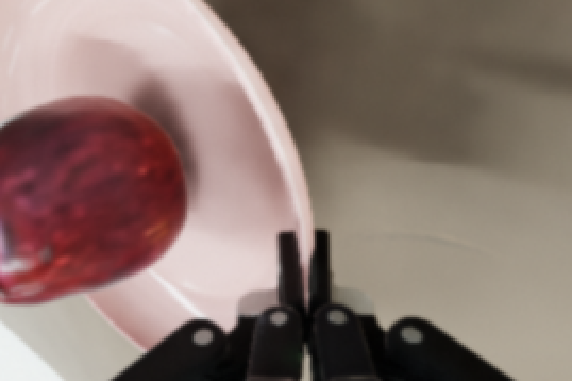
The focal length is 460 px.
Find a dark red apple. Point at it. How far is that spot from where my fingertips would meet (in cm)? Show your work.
Where the fingertips would meet: pixel (301, 252), depth ≈ 16.5 cm
Dark red apple: pixel (96, 160), depth ≈ 15.5 cm
Ahead = object depth − fingertip depth = 15.5 − 16.5 = -1.0 cm
Right of the fingertips ≈ -6.9 cm
Down from the fingertips ≈ -3.2 cm
Total distance = √(ahead² + right² + down²) = √((-1.0)² + (-6.9)² + (-3.2)²) = 7.7 cm
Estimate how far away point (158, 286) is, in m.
0.253
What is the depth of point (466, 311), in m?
0.212
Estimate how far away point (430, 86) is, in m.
0.180
